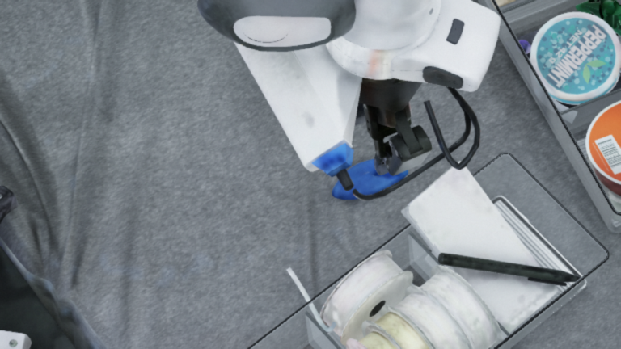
Question: Measure how far the clear tray near (534, 200) and the white ribbon spool near (434, 329) are from each other.
Answer: 17 cm

Question: what's the real distance pixel (434, 159) to the black pen near (561, 276)
Answer: 22 cm

Question: I'd like the distance from the camera to the clear tray near (534, 200).
Answer: 185 cm

Question: camera to the white ribbon spool near (434, 329) distance pls
Answer: 175 cm

Question: What is the distance between the pale yellow spool near (411, 334) and pixel (47, 233), measured point to point?
Answer: 33 cm

